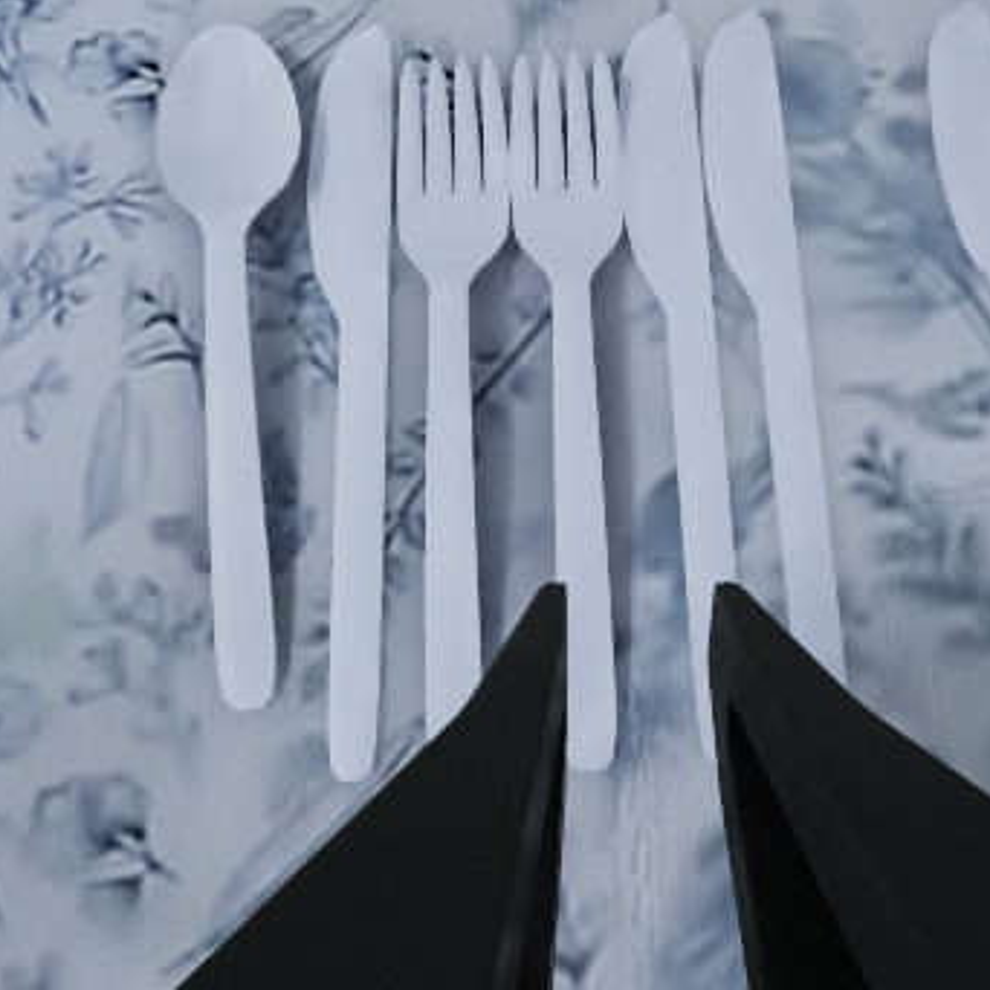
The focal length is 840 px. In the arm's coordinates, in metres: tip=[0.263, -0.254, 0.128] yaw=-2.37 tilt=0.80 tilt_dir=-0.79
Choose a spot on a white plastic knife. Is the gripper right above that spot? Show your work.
White plastic knife: pixel (351, 79)
Going straight down, the gripper lands at: (623, 632)
Offset right in the image ≈ -0.064 m
Offset up in the image ≈ 0.129 m
Image right, in the arm's axes = (cos(yaw), sin(yaw)) = (cos(-2.37), sin(-2.37)) = (-0.717, -0.697)
Image up, in the arm's axes = (-sin(yaw), cos(yaw)) = (0.697, -0.717)
Move = offset right · image right + offset up · image up = -0.064 · (-0.717, -0.697) + 0.129 · (0.697, -0.717) = (0.136, -0.048) m
Goal = tip + move = (0.263, -0.254) + (0.136, -0.048) = (0.399, -0.302) m
Length of the move = √(0.136² + (-0.048)²) = 0.144 m
Lined up (within 0.02 m)? 0.144 ≥ 0.02, so no
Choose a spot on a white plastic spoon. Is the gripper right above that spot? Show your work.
White plastic spoon: pixel (235, 169)
Going straight down, the gripper lands at: (623, 632)
Offset right in the image ≈ -0.089 m
Offset up in the image ≈ 0.105 m
Image right, in the arm's axes = (cos(yaw), sin(yaw)) = (cos(-2.37), sin(-2.37)) = (-0.717, -0.697)
Image up, in the arm's axes = (-sin(yaw), cos(yaw)) = (0.697, -0.717)
Move = offset right · image right + offset up · image up = -0.089 · (-0.717, -0.697) + 0.105 · (0.697, -0.717) = (0.137, -0.013) m
Goal = tip + move = (0.263, -0.254) + (0.137, -0.013) = (0.400, -0.267) m
Length of the move = √(0.137² + (-0.013)²) = 0.138 m
Lined up (within 0.02 m)? 0.138 ≥ 0.02, so no
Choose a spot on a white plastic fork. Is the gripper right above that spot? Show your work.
White plastic fork: pixel (571, 250)
Going straight down, the gripper lands at: (623, 632)
Offset right in the image ≈ -0.010 m
Offset up in the image ≈ 0.083 m
Image right, in the arm's axes = (cos(yaw), sin(yaw)) = (cos(-2.37), sin(-2.37)) = (-0.717, -0.697)
Image up, in the arm's axes = (-sin(yaw), cos(yaw)) = (0.697, -0.717)
Move = offset right · image right + offset up · image up = -0.010 · (-0.717, -0.697) + 0.083 · (0.697, -0.717) = (0.065, -0.053) m
Goal = tip + move = (0.263, -0.254) + (0.065, -0.053) = (0.328, -0.307) m
Length of the move = √(0.065² + (-0.053)²) = 0.084 m
Lined up (within 0.02 m)? 0.084 ≥ 0.02, so no
